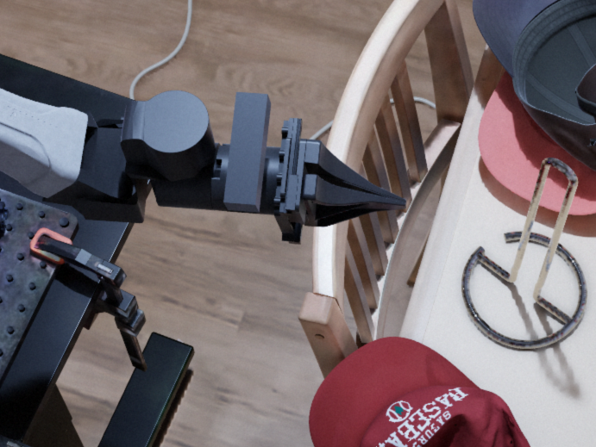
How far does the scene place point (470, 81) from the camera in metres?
2.046

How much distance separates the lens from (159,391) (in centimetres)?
246.8

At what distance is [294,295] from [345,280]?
80.1 centimetres

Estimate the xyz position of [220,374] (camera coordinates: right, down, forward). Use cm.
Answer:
(-12.0, 23.4, 257.0)

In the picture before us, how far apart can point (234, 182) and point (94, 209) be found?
15.7 cm

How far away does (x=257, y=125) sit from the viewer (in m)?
1.293

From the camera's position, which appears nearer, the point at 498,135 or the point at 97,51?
the point at 498,135

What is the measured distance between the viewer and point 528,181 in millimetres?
1788

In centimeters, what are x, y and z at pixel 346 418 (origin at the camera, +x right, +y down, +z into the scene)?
(5.0, 20.0, 169.9)

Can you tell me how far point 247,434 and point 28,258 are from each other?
36.06 inches

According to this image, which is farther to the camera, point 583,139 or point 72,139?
point 583,139

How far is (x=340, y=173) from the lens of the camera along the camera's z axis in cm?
136.6

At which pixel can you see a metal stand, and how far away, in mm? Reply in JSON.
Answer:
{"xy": [527, 344], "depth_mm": 1737}

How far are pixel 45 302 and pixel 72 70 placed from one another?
1198 mm

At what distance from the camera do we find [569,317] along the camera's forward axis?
174.7 cm

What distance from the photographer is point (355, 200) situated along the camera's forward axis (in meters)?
1.375

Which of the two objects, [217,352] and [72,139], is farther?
[217,352]

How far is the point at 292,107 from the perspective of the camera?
2768mm
